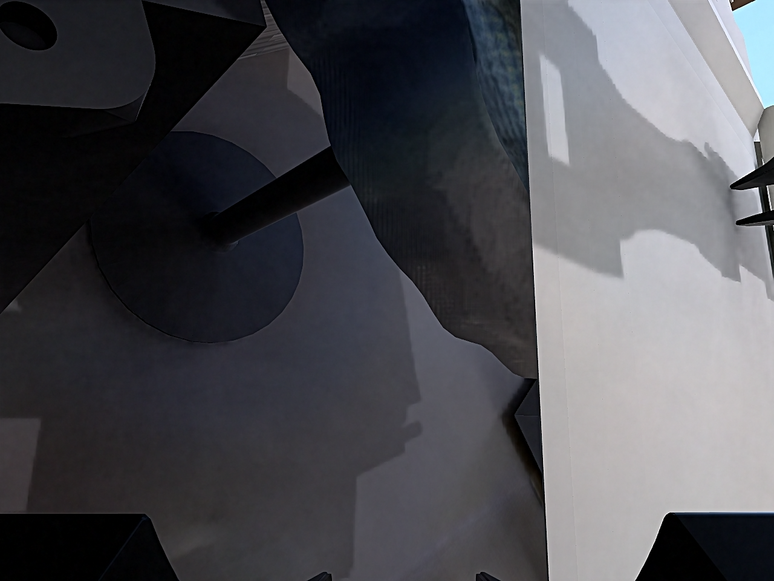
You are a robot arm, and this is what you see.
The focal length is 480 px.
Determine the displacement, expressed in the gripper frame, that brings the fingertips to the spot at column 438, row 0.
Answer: 12 millimeters to the right; 170 millimeters up; 97 millimeters forward
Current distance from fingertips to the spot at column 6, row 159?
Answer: 170 millimeters
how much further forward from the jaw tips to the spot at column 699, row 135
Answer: 235 millimeters
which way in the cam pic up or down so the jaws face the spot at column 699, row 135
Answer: up
